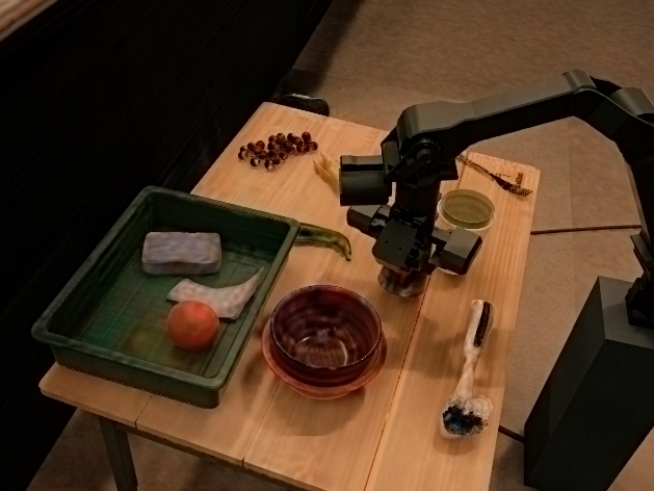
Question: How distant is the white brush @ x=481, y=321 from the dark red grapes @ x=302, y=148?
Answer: 50.5 cm

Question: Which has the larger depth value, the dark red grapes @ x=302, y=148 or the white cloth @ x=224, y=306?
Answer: the dark red grapes

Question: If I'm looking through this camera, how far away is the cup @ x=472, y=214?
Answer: 106.6 cm

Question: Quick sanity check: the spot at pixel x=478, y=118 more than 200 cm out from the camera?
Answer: no

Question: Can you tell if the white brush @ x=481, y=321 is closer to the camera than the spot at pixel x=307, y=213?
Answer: yes

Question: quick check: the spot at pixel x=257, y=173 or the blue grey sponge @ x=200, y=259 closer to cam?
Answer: the blue grey sponge @ x=200, y=259

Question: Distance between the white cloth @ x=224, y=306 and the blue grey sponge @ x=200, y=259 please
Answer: 8.6 cm

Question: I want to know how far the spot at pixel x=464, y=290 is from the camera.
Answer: 105.3 cm

